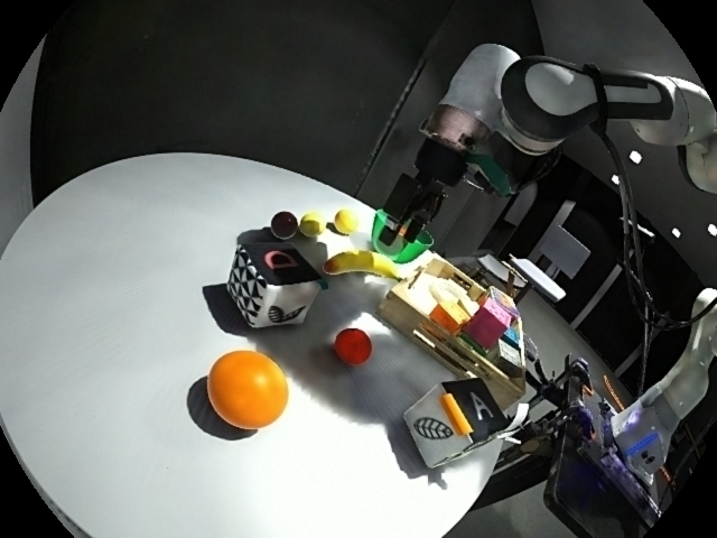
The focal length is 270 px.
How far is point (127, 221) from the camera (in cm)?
31.5
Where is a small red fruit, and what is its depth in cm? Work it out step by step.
Location: (346, 344)
Edges: (353, 328), (353, 365)
Apparent size = 365 − 328 = 37 px
Real size ≈ 4.4 cm
Depth = focal length × real size / apparent size = 270 × 4.4 / 37 = 32.1 cm
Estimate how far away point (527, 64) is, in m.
0.178
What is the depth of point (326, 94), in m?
0.951
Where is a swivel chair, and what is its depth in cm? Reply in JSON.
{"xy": [540, 279], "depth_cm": 164.8}
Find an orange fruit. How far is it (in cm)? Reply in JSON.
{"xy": [261, 383], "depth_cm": 17.8}
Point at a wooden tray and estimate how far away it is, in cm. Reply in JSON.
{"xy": [403, 318], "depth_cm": 40.8}
